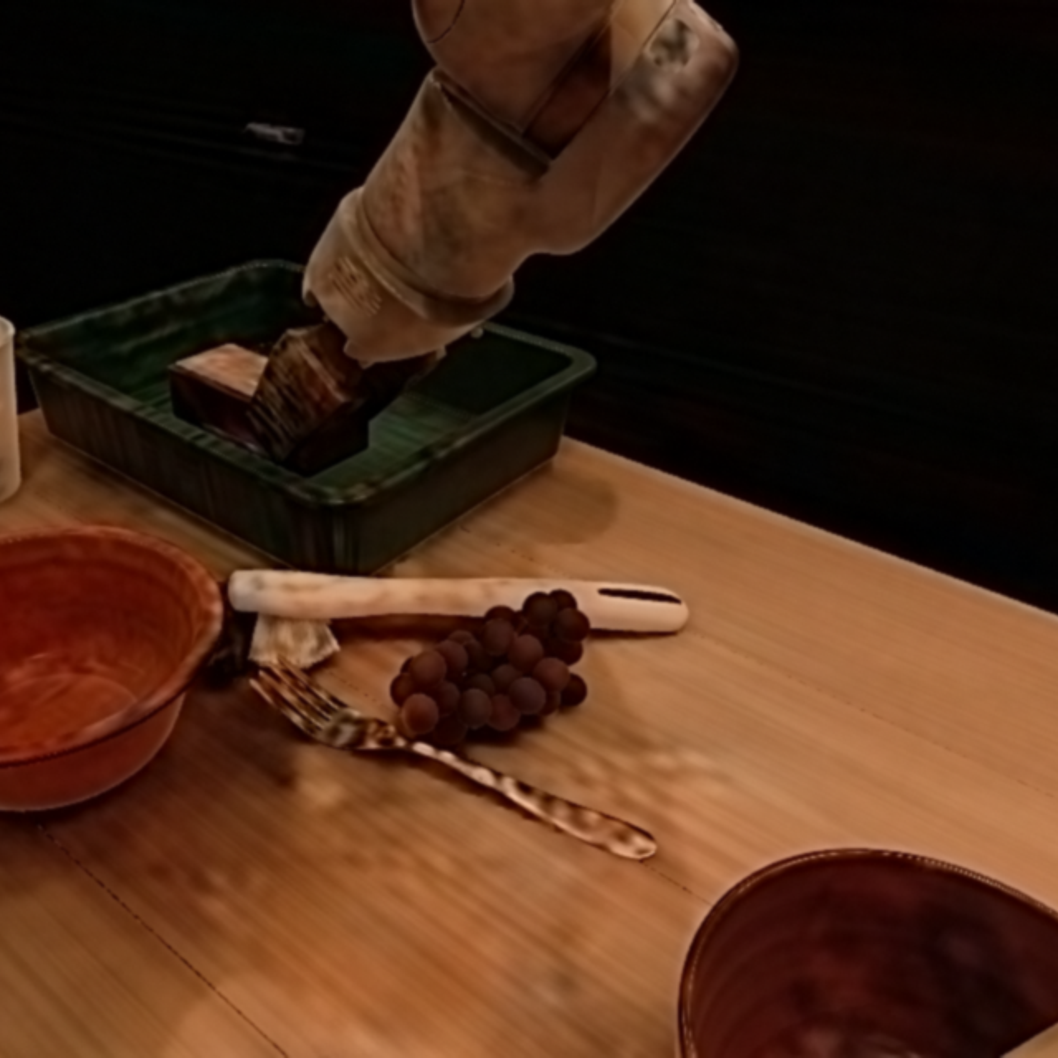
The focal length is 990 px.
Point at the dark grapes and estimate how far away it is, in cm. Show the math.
Position in the image: (514, 665)
Edge pixels: (395, 703), (584, 639)
Size in pixels = sqrt((584 - 395)^2 + (703 - 639)^2) = 200 px
Actual size ≈ 9.4 cm
Distance from the camera = focal length * actual size / size in pixels = 990 * 9.4 / 200 = 46.5 cm
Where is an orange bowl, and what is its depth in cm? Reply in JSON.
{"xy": [52, 701], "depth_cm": 47.4}
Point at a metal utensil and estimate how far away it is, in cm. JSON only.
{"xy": [359, 728], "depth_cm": 46.6}
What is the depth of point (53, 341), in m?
0.707
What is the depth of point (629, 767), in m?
0.450
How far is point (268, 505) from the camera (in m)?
0.556
